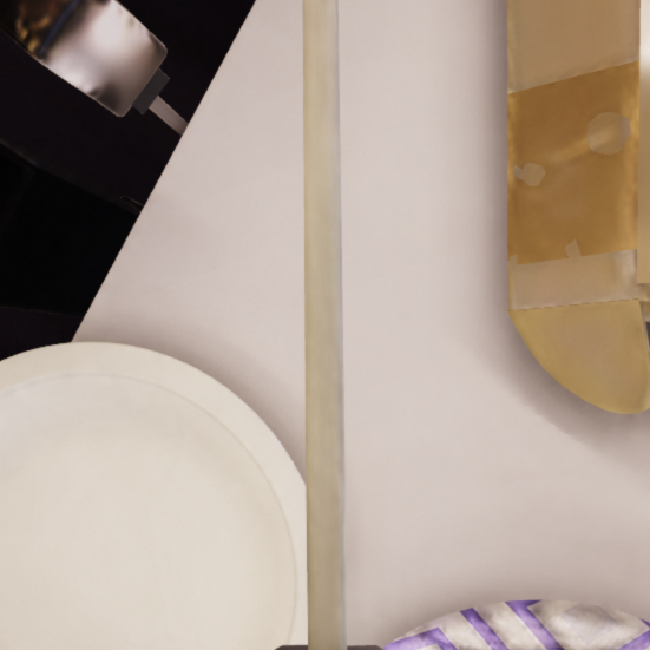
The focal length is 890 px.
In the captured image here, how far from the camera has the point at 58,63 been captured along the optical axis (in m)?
0.202

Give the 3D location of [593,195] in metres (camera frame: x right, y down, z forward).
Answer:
(0.071, -0.033, 0.238)

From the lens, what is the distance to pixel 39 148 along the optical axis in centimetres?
110.4

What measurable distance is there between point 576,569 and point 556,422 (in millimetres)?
48

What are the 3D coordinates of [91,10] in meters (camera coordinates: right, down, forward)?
(-0.048, -0.063, 0.199)

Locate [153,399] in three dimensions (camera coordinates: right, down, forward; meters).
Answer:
(-0.054, 0.025, 0.284)

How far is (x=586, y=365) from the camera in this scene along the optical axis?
0.810 feet

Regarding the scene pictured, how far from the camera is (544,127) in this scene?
0.815ft

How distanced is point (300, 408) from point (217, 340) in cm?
3.5

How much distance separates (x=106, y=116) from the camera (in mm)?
1094

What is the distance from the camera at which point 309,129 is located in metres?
0.104

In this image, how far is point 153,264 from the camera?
0.972 ft

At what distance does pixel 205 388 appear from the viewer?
0.903ft

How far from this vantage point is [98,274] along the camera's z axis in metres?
0.566
